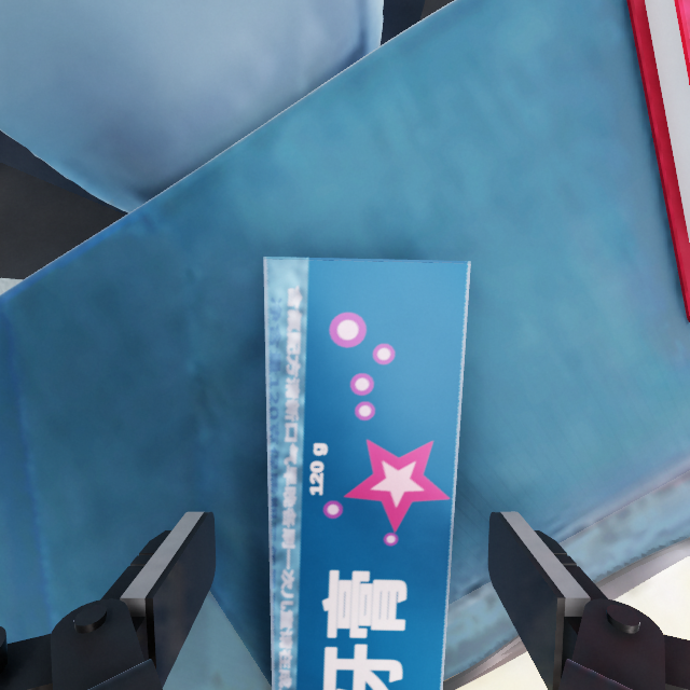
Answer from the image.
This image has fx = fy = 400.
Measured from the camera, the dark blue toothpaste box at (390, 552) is 4.2 inches away.
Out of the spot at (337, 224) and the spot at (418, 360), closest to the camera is the spot at (418, 360).
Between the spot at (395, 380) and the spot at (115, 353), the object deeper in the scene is the spot at (115, 353).
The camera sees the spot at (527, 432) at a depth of 5.5 inches.
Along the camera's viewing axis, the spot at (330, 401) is 4.0 inches out.
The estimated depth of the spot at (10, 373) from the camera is 5.4 inches.
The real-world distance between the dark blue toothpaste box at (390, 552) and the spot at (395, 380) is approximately 1.8 inches.
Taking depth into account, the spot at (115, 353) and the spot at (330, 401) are 3.3 inches apart.
